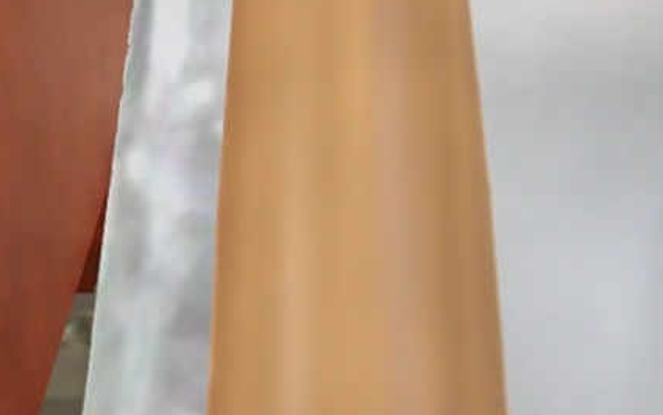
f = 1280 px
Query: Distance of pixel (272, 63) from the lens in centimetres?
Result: 13.6
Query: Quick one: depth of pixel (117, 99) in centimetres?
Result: 58.1
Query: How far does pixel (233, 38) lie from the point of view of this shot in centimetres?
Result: 14.5
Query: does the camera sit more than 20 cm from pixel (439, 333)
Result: No.
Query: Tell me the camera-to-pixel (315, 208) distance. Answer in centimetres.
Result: 12.4
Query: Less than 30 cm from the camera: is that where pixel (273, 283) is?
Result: Yes.
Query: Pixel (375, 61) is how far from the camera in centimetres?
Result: 13.3
